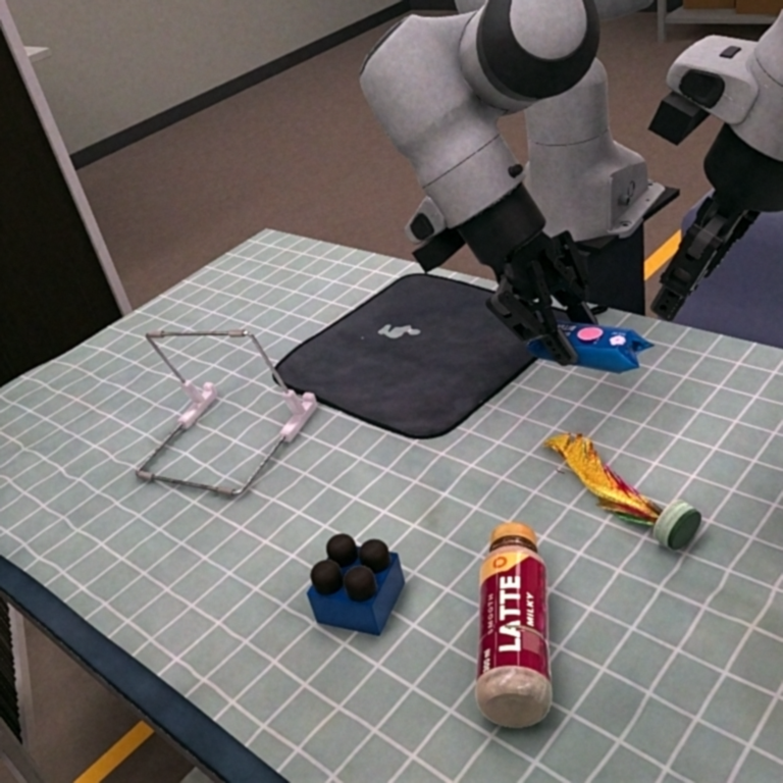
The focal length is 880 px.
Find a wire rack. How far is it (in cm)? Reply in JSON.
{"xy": [307, 408], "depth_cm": 101.6}
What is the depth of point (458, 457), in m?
0.911
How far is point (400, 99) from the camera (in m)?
0.781
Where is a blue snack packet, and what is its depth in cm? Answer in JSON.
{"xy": [616, 345], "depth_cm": 83.0}
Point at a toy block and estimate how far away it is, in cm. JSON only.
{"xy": [361, 581], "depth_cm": 72.4}
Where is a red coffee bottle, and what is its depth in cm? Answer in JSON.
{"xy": [520, 635], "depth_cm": 65.7}
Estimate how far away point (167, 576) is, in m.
0.854
